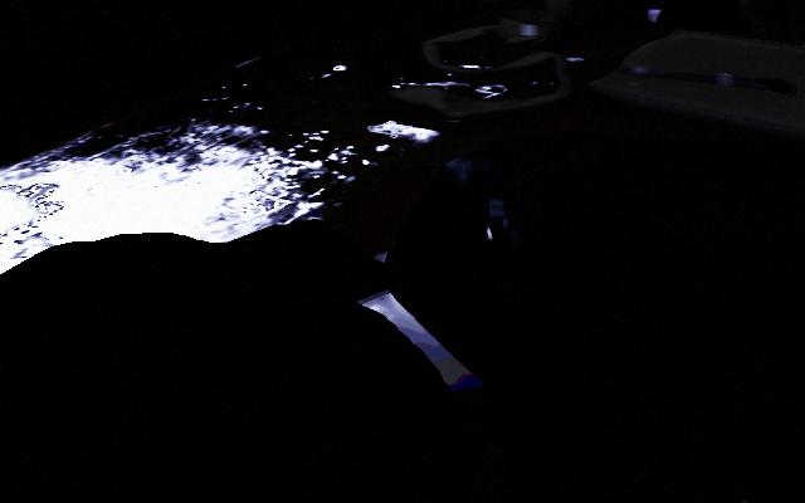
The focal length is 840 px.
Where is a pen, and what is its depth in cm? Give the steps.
Location: (721, 78)
Endpoints: (619, 67), (768, 83)
Size in pixels = √((768 − 619)² + (83 − 67)²) = 150 px
Physical size ≈ 16.2 cm
Distance from the camera = focal length × physical size / size in pixels = 840 × 16.2 / 150 = 90.7 cm
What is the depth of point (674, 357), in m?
0.361
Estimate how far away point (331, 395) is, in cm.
46.8
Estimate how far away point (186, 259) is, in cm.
60.4
